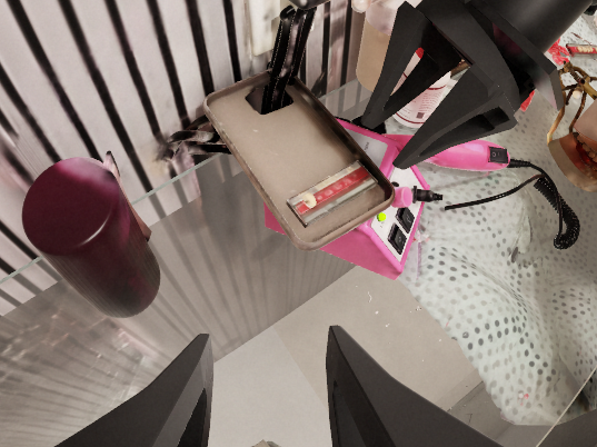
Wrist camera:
Q1. I want to know how far the small flat rectangular box near <321, 204> is from the camera. I need it in m.
A1. Around 0.278 metres.

Q2. I want to know how far the brown phone case near <302, 145> is from the camera. I need it in m.
A2. Around 0.311 metres.

Q3. I want to know how far the purple flask near <77, 209> is from the camera. I need it in m.
A3. Around 0.223 metres.

Q4. I want to know how far the black coiled cord near <567, 237> is from the camera. I need it in m.
A4. Around 0.312 metres.

